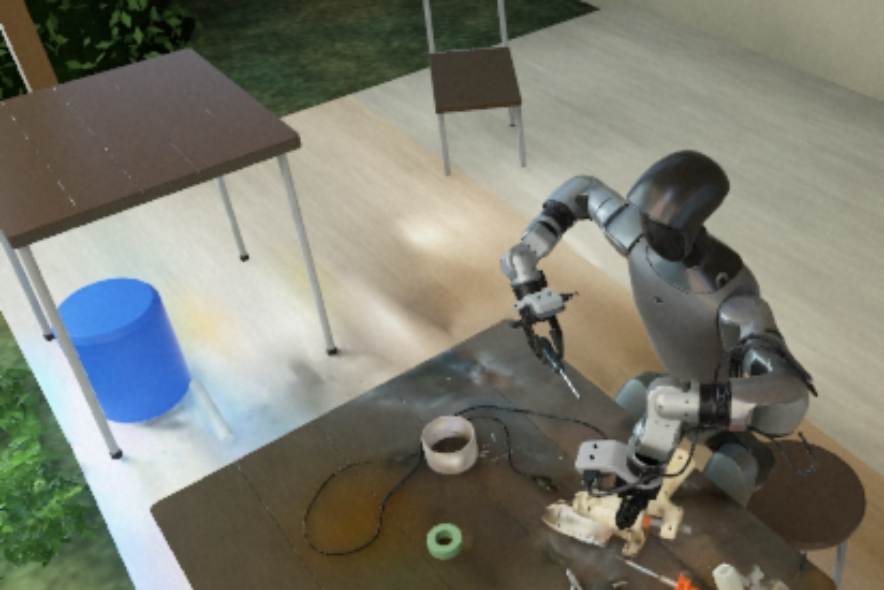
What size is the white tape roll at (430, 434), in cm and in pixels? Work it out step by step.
True size: about 10.2 cm
Opposite edges: (450, 416), (450, 474)
Size in pixels = 474 - 416 = 58 px
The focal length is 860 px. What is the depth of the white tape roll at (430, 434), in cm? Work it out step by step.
Distance = focal length * true size / size in pixels = 860 * 10.2 / 58 = 151.2 cm
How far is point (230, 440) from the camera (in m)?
2.541
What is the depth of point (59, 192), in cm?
212.6
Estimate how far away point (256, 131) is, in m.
2.336
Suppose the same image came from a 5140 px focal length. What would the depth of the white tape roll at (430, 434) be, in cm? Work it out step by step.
Distance = focal length * true size / size in pixels = 5140 * 10.2 / 58 = 903.9 cm
